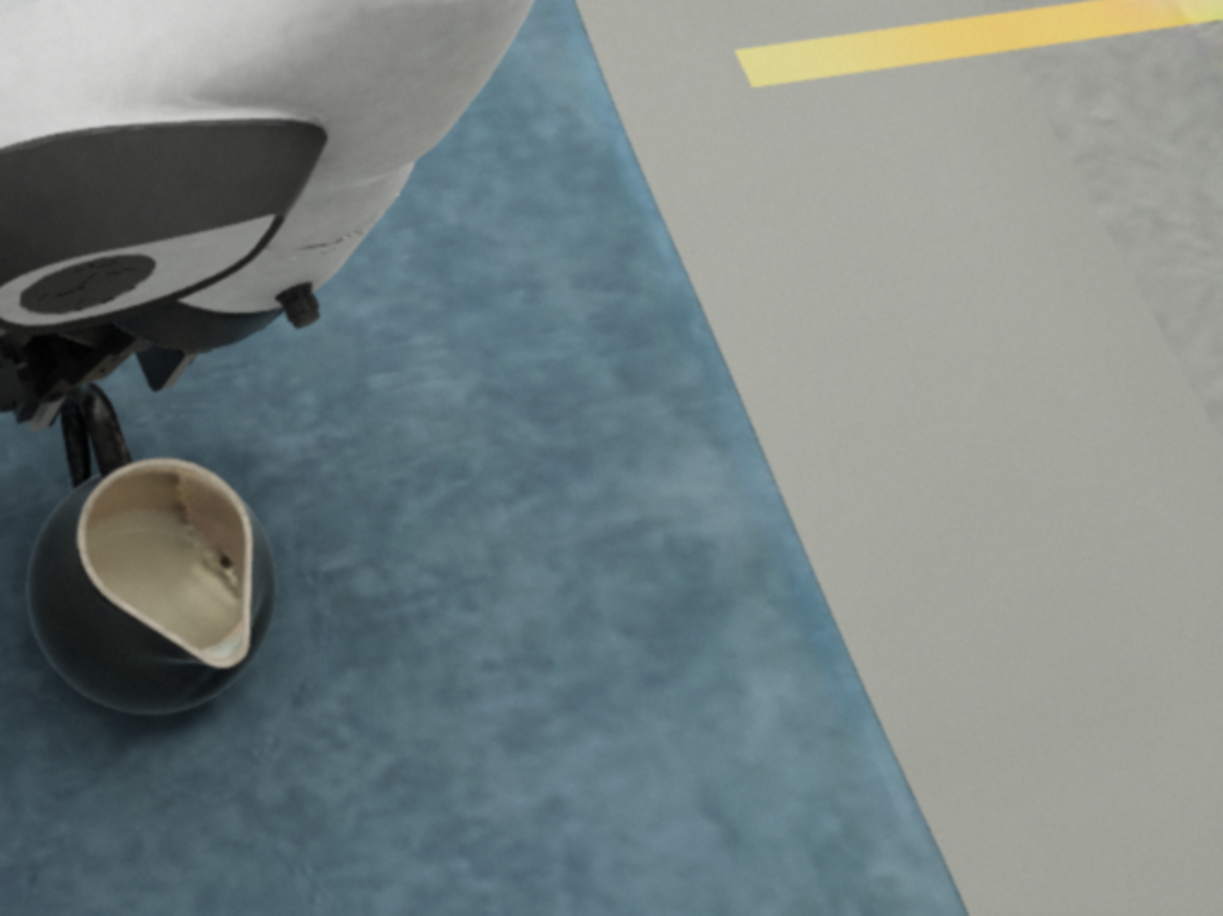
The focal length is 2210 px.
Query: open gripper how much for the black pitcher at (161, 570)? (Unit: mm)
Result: 90
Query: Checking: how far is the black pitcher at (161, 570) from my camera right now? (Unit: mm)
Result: 836
